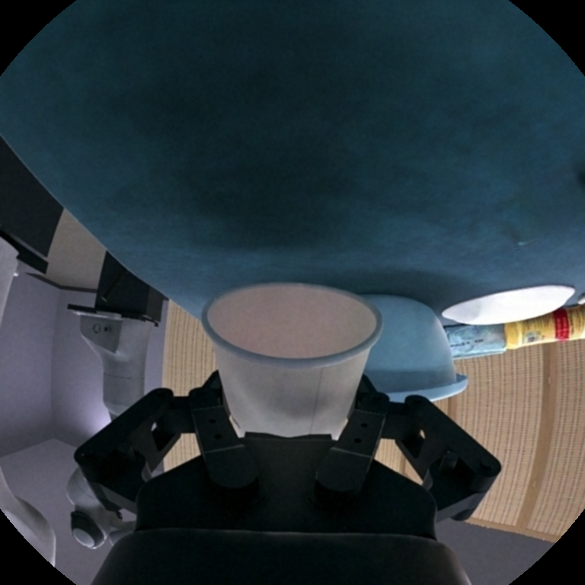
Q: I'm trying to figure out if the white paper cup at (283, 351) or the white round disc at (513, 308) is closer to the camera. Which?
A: The white paper cup.
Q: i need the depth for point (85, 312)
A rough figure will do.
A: 44 cm.
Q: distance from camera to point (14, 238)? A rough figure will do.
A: 11 cm.
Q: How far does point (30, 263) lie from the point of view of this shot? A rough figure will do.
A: 13 cm.
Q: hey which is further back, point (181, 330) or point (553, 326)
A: Point (181, 330).
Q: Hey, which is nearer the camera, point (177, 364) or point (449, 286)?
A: Point (449, 286).
